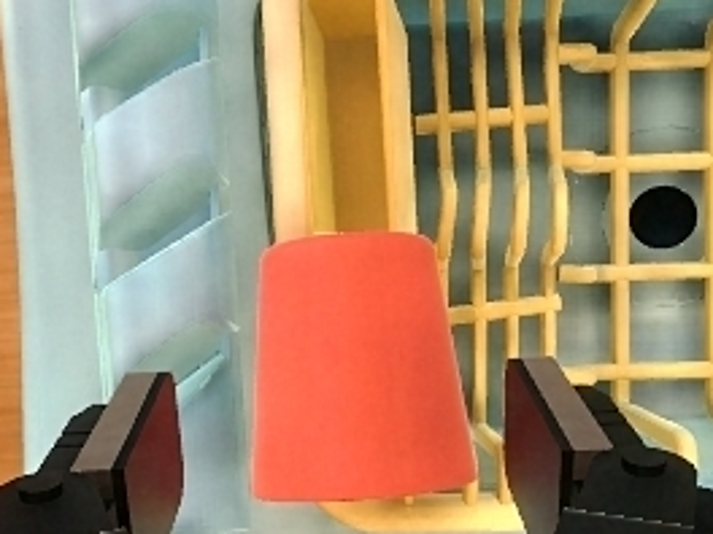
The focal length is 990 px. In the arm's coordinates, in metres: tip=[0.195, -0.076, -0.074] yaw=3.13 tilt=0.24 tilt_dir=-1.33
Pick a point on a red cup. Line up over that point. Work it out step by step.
Red cup: at (352, 335)
Where the gripper would land: (347, 413)
Offset right in the image ≈ 0.002 m
Offset up in the image ≈ 0.013 m
Image right, in the arm's axes = (cos(yaw), sin(yaw)) = (cos(3.13), sin(3.13)) = (-1.000, 0.012)
Image up, in the arm's axes = (-sin(yaw), cos(yaw)) = (-0.012, -1.000)
Move = offset right * image right + offset up * image up = 0.002 * (-1.000, 0.012) + 0.013 * (-0.012, -1.000) = (-0.002, -0.013) m
Target = tip + move = (0.195, -0.076) + (-0.002, -0.013) = (0.193, -0.089) m
Length of the move = sqrt((-0.002)^2 + (-0.013)^2) = 0.013 m
Lined up before the move (within 0.02 m)? 0.013 < 0.02, so yes
